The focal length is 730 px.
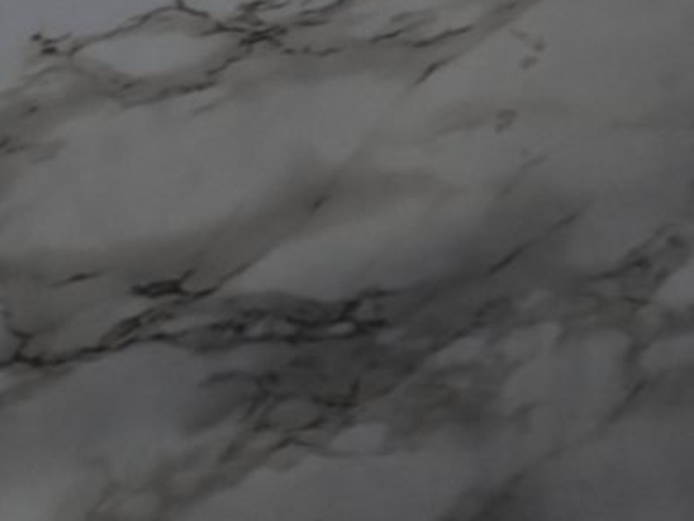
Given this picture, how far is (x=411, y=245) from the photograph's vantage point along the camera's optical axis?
188 millimetres

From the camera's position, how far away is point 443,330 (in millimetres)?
173

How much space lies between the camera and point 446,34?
0.731 feet

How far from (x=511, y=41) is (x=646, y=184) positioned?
62 mm

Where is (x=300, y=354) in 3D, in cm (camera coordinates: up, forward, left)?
(-2.4, 17.9, 1.1)

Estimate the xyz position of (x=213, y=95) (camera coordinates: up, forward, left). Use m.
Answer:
(0.050, 0.232, 0.041)

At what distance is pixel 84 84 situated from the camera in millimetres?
249

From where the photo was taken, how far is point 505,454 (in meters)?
0.15

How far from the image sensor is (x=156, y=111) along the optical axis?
0.770ft

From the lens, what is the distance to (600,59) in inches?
8.05

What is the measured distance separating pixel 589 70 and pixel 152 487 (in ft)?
0.52

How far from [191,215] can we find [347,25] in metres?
0.08

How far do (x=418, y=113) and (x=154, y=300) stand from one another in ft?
0.29

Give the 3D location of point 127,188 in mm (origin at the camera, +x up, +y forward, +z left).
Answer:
(21, 221, 65)

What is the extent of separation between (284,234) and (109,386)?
2.37 inches

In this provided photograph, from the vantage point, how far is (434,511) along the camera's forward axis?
152mm

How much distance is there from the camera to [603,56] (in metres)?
0.20
